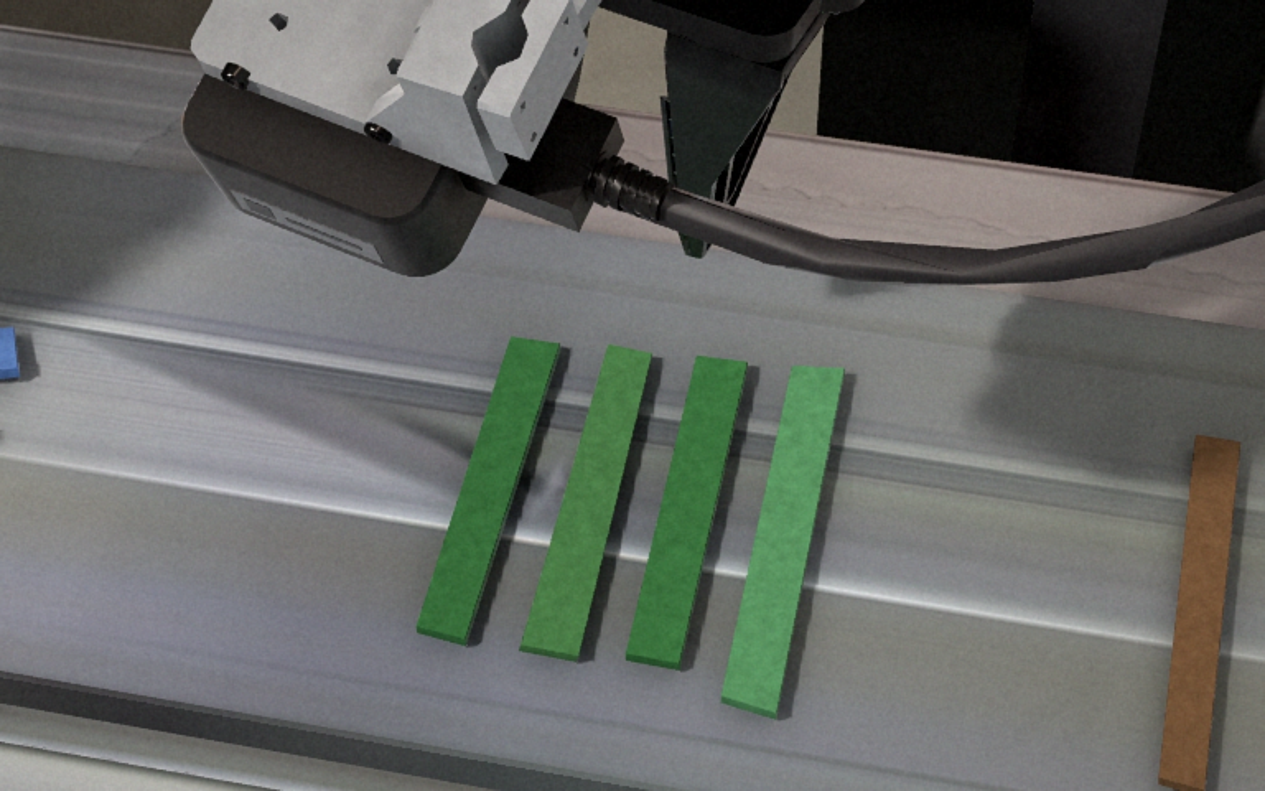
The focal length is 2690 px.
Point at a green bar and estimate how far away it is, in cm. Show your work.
Location: (807, 401)
Edges: (756, 533), (810, 543)
Size in the image = sqrt((810 - 756)^2 + (543 - 533)^2) = 55 px
Physical size ≈ 1.1 cm
Distance from the camera = focal length * physical size / size in the image = 2690 * 1.1 / 55 = 53.8 cm
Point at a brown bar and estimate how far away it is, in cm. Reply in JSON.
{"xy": [1188, 709], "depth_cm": 52.5}
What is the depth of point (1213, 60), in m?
1.408
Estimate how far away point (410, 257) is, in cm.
40.2
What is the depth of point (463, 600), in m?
0.543
